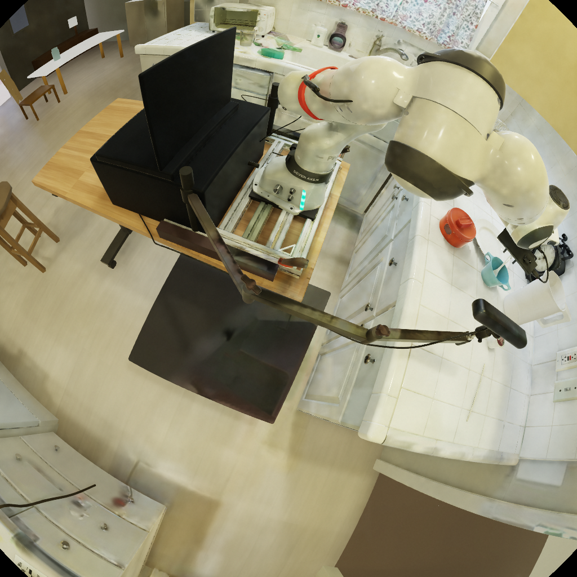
For this image, is the camera closer to the spot at (244, 445) or not, when compared with the spot at (369, 285)? Answer: nope
the depth at the spot at (433, 289)? Answer: 662 millimetres
What's the camera depth reading for the spot at (361, 198)? Answer: 1666 millimetres
Give me the range from the camera to the spot at (263, 105). Answer: 1267 millimetres
Checking: how far is the spot at (240, 509) from my camera right now? Answer: 1091 millimetres
